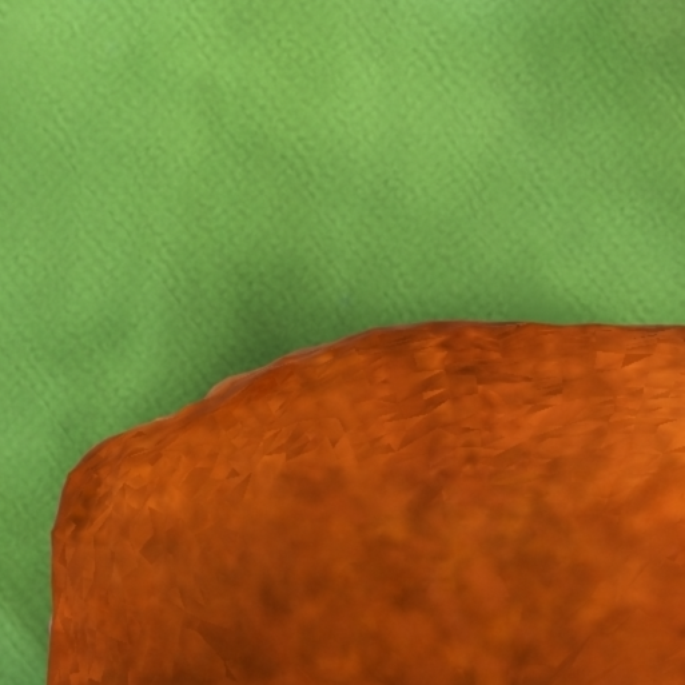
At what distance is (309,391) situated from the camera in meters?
0.189

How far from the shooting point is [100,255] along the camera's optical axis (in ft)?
0.802

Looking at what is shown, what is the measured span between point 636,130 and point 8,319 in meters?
0.100

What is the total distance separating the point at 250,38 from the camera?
24.5 centimetres

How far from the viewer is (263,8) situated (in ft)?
0.807

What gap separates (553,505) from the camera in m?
0.185

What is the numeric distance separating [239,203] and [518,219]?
4.2 centimetres

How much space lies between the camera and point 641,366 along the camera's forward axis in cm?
19.0

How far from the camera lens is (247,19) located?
24.6cm

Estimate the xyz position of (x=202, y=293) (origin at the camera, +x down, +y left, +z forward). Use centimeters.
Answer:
(-0.7, 2.1, 24.3)

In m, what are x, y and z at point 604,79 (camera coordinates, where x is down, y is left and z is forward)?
(-0.040, -0.040, 0.249)

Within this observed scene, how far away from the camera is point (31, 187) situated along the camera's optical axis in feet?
0.808

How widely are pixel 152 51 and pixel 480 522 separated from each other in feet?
0.322

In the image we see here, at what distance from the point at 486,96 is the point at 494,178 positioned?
0.040 feet

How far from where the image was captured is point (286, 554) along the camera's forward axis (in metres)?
0.185

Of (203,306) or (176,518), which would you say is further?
(203,306)

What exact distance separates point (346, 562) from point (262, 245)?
71 mm

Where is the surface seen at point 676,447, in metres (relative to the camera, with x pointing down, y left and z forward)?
(0.012, -0.038, 0.186)

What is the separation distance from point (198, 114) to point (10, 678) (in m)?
0.090
